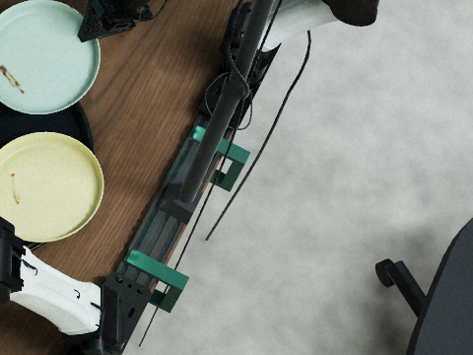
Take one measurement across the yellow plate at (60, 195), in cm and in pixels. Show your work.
Real size ≈ 17.9 cm
Edge pixels: (4, 146), (85, 224)
Size in pixels = √((85 − 4)² + (224 − 146)²) = 112 px
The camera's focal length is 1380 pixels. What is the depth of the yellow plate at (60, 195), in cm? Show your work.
Depth = focal length × real size ÷ size in pixels = 1380 × 17.9 ÷ 112 = 220.6 cm
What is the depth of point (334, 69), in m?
3.150
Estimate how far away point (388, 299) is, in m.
2.913
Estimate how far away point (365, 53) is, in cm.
318.0
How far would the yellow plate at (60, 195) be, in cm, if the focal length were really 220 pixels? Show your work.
Depth = focal length × real size ÷ size in pixels = 220 × 17.9 ÷ 112 = 35.2 cm
